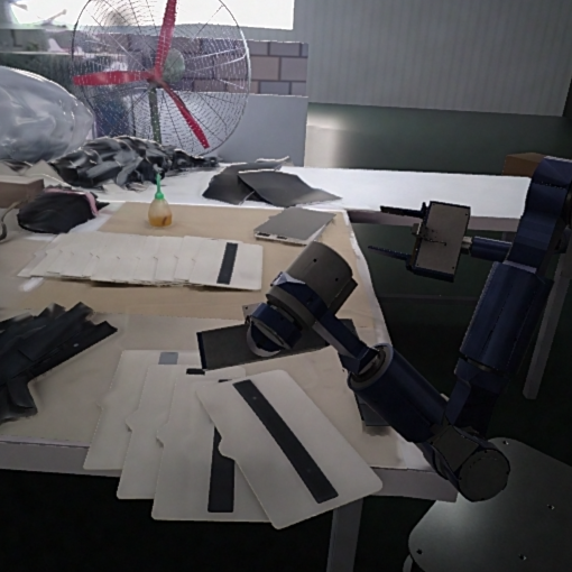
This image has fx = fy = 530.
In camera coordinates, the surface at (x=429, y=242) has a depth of 1.09 m.
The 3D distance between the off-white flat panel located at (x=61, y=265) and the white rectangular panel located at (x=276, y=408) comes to 0.70 m.
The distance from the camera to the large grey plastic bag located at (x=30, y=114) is 2.01 m.
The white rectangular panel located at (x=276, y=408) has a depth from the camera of 0.81 m.
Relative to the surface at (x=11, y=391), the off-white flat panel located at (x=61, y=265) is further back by 0.43 m.
